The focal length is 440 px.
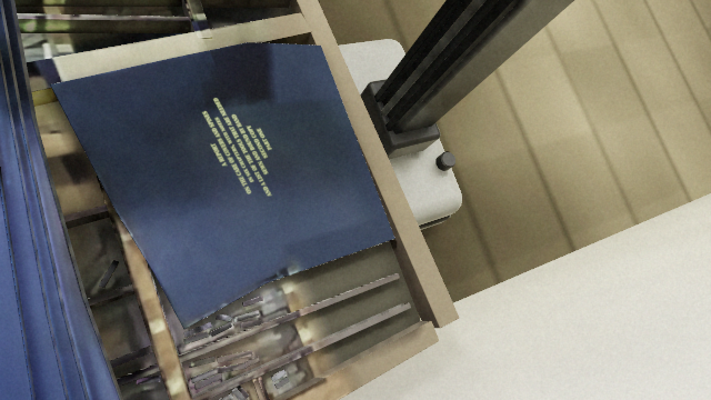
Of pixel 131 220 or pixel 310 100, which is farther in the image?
pixel 310 100

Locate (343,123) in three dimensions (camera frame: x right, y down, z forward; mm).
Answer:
(-13, -83, 486)

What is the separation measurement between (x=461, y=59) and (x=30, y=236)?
0.624 metres

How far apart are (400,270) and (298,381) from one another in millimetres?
159

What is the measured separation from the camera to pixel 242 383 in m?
0.355

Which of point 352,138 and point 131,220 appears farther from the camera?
point 352,138

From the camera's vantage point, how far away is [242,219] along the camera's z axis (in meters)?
0.395

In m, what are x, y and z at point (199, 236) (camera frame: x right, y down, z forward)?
(-0.131, 0.030, 0.372)

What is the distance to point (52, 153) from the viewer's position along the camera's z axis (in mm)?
368

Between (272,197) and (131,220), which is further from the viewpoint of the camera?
(272,197)

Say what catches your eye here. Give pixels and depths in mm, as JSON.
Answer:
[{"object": "dark blue book cover", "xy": [223, 126], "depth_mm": 418}]

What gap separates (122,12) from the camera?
0.441 metres

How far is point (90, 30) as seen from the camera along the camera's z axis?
41.5cm

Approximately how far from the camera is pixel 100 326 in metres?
0.341

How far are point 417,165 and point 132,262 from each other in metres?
0.764

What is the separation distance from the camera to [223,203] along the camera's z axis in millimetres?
392

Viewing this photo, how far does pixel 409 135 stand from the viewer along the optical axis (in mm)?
944

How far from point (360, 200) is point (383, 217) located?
3.1cm
